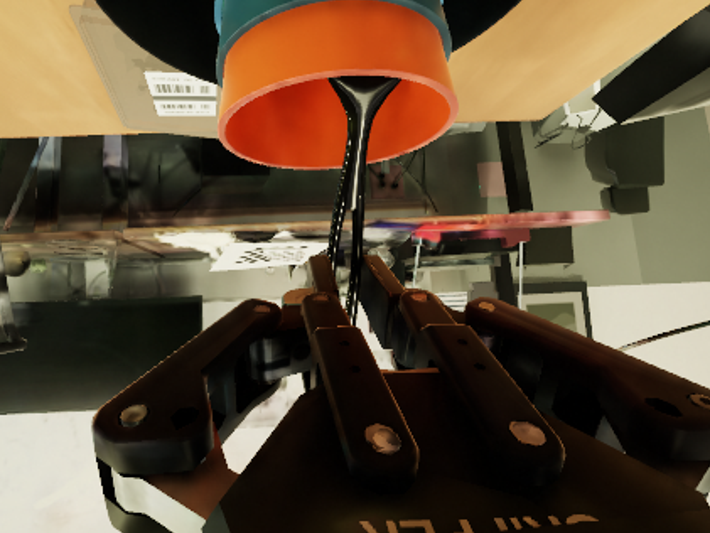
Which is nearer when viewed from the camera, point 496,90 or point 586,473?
point 586,473

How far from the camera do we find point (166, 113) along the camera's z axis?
31.3 centimetres

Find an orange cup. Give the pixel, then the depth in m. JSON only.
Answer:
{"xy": [339, 39], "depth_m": 0.098}

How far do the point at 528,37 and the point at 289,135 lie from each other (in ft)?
0.80

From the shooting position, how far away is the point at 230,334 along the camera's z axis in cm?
10.2

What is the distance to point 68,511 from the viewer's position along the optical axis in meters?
1.40

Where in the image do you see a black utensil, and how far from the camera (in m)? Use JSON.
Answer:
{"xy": [360, 90], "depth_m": 0.134}

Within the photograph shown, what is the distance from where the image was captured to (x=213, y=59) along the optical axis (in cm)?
19.7

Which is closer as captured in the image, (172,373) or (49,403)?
(172,373)

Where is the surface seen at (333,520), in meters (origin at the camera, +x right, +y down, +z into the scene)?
(-0.005, 0.038, 0.065)

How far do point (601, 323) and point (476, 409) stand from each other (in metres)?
2.06

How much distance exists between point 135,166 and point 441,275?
4.436 ft

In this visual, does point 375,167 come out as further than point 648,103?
Yes

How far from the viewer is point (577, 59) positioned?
357 millimetres

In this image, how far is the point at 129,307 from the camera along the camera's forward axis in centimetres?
132.9

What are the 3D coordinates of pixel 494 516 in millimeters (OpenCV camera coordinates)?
(20, 38, 71)

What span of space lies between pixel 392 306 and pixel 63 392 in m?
1.57

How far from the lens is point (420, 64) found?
0.345 feet

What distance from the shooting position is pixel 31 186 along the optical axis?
1.44 m
